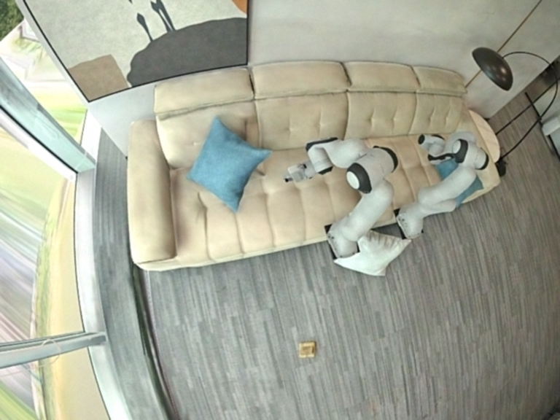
Camera-to-point at (270, 125) range?
A) 3.14m
B) 1.50m
=> B) 1.50m
Tell me how far into the scene the black floor lamp near (499, 67) sits, measured from the camera.
A) 1.04m
B) 1.80m
=> A) 1.04m
For this image, determine the depth of the blue cushion near (237, 160).
A) 1.27m
B) 2.39m
C) 8.52m
D) 4.51m
=> A) 1.27m
what is distance of the point at (199, 399) to the camera
A) 2.33m
B) 1.45m
=> B) 1.45m
I'm wondering how far the black floor lamp near (499, 67) is from the point at (459, 242).
A) 1.61m
B) 1.05m
=> A) 1.61m
Determine whether the point at (434, 157) is positioned at a distance of less than 3.2m from the camera.
A) Yes
B) No
=> A) Yes
Give the depth of the point at (459, 242) relative to the camera.
A) 2.02m
B) 1.37m
=> A) 2.02m
